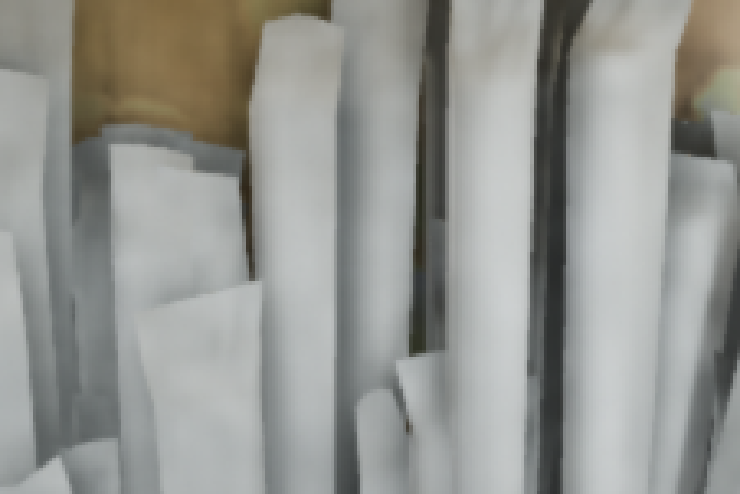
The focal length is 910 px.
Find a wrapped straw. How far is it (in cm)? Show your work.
Position in the image: (489, 371)
Edges: (445, 387), (527, 390)
Apparent span = sqrt((527 - 445)^2 + (390 - 387)^2) = 82 px
Physical span ≈ 1.3 cm
Depth = focal length * physical span / apparent span = 910 * 1.3 / 82 = 14.4 cm
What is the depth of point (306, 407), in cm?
15.9
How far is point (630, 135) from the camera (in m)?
0.128
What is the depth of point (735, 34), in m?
0.158
